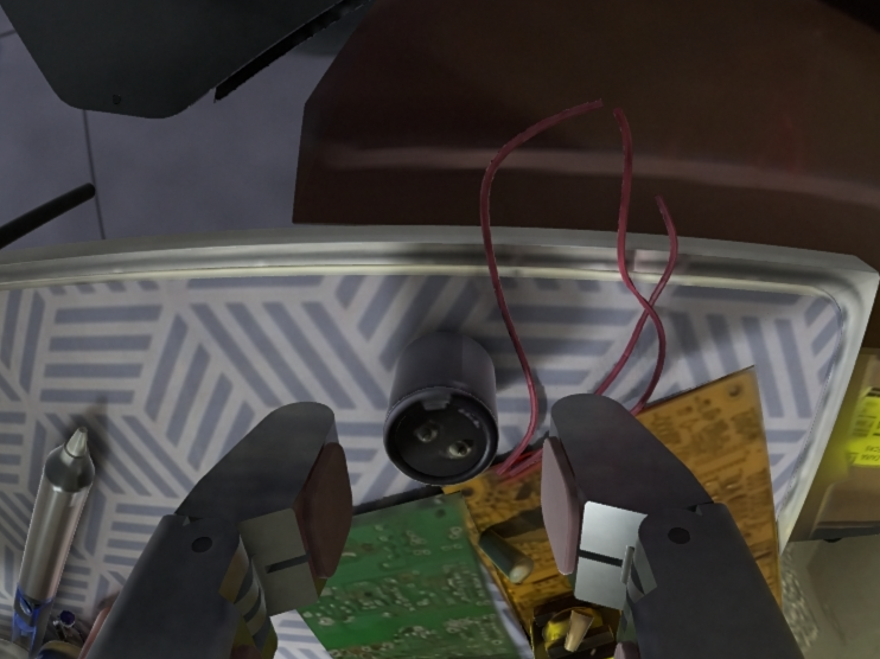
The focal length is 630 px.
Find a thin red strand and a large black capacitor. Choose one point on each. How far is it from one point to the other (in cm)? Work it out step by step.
Thin red strand: pixel (591, 108), depth ≈ 14.4 cm
Large black capacitor: pixel (446, 422), depth ≈ 17.9 cm
Gap across the image ≈ 8.7 cm
Depth gap = 17.9 − 14.4 = 3.5 cm
Straight-line distance = √(gap across the image² + depth gap²) = √(8.7² + 3.5²) = 9.4 cm
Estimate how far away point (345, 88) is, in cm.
29.7
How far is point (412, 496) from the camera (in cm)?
24.5
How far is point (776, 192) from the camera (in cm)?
30.4
